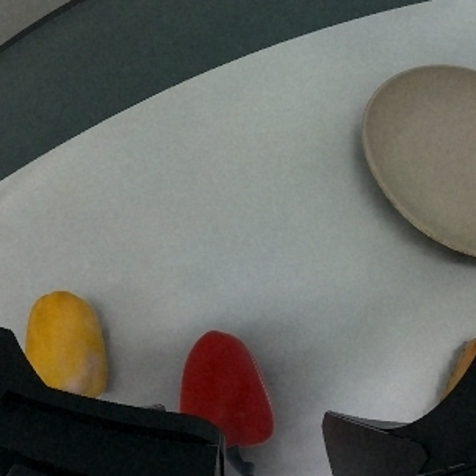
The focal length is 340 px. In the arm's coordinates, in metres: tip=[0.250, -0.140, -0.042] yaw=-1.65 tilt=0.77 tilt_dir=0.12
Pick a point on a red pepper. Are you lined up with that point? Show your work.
Red pepper: pixel (240, 403)
Going straight down, the gripper lands at: (259, 411)
Gap right in the picture ~ -0.010 m
Gap up in the picture ~ 0.004 m
Picture right, in the arm's axes = (cos(yaw), sin(yaw)) = (cos(-1.65), sin(-1.65)) = (-0.079, -0.997)
Picture up, in the arm's axes = (-sin(yaw), cos(yaw)) = (0.997, -0.079)
Move = gap right * picture right + gap up * picture up = -0.010 * (-0.079, -0.997) + 0.004 * (0.997, -0.079) = (0.005, 0.010) m
Goal = tip + move = (0.250, -0.140) + (0.005, 0.010) = (0.255, -0.130) m
Length of the move = sqrt(0.005**2 + 0.010**2) = 0.011 m
Lined up (within 0.02 m)? 0.011 < 0.02, so yes
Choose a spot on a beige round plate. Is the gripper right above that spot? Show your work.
Beige round plate: pixel (447, 132)
Going straight down, the gripper lands at: (259, 411)
Gap right in the picture ~ 0.176 m
Gap up in the picture ~ 0.231 m
Picture right, in the arm's axes = (cos(yaw), sin(yaw)) = (cos(-1.65), sin(-1.65)) = (-0.079, -0.997)
Picture up, in the arm's axes = (-sin(yaw), cos(yaw)) = (0.997, -0.079)
Move = gap right * picture right + gap up * picture up = 0.176 * (-0.079, -0.997) + 0.231 * (0.997, -0.079) = (0.216, -0.194) m
Goal = tip + move = (0.250, -0.140) + (0.216, -0.194) = (0.466, -0.334) m
Length of the move = sqrt(0.216**2 + (-0.194)**2) = 0.290 m
Lined up (within 0.02 m)? 0.290 >= 0.02, so no
